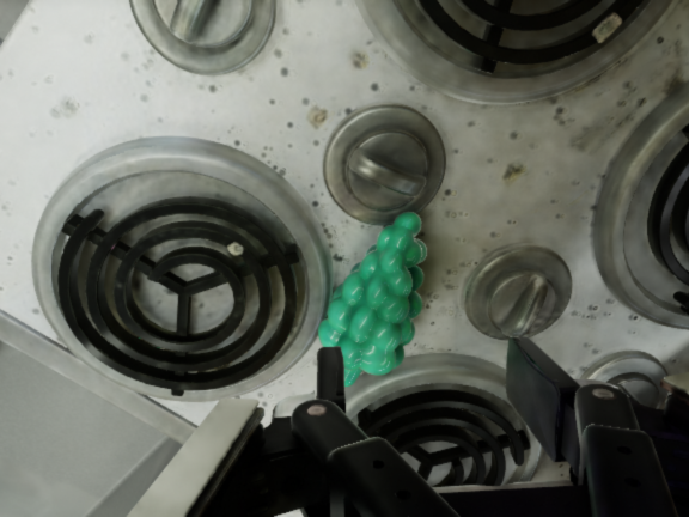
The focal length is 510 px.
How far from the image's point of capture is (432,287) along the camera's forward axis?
253mm

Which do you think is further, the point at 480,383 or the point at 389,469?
the point at 480,383

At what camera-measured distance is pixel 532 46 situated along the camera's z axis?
0.659 ft

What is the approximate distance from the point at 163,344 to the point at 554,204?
0.19 meters

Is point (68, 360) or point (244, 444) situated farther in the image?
point (68, 360)

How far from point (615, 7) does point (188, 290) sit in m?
0.20

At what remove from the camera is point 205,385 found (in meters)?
0.25

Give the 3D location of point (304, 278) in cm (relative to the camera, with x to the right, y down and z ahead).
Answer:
(-1.9, 0.9, 23.9)

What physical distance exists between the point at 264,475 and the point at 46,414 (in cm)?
31.2

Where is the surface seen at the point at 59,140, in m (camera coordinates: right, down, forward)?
(-0.118, -0.049, 0.211)

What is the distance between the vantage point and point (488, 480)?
29.8 centimetres

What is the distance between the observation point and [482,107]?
8.51 inches

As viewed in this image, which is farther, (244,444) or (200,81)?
(200,81)

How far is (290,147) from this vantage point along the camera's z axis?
8.60 inches

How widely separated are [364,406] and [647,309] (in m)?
0.15

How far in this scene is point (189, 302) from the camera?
234mm

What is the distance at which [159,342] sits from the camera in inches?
9.25
